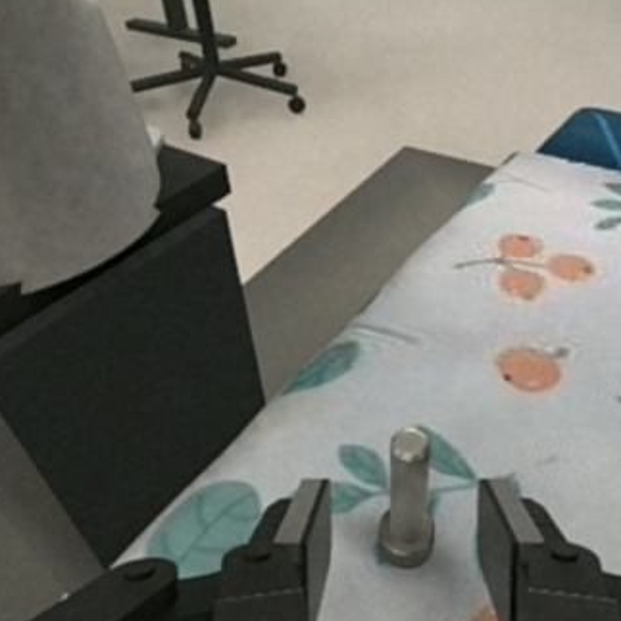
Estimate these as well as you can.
Q1. How much farther than the spot at (x=91, y=24) is the spot at (x=216, y=423) from the camera, in millimetres? Digits only.
A1. 111

Q2. Estimate how far from the lens the spot at (x=331, y=596) is. Give it in millimetres. Digits only.
A2. 161

Q3. Depth of the spot at (x=564, y=177) from the viewer, in millimetres? Digits only.
A3. 326

Q4. Compared with the spot at (x=16, y=74), is the spot at (x=210, y=354) closer to the camera? True or false?
A4. False

Q5. What depth does the camera see the spot at (x=525, y=175) at, in millimetres? Digits only.
A5. 330

Q6. Find the real distance, not the image one, between the spot at (x=16, y=74) and the spot at (x=210, y=354). Give it in millimetres. Digits only.
A6. 175

Q7. Taking depth into account, what's the distance between the spot at (x=331, y=596) and the spot at (x=216, y=423), in millimetres? Digits only.
A7. 238

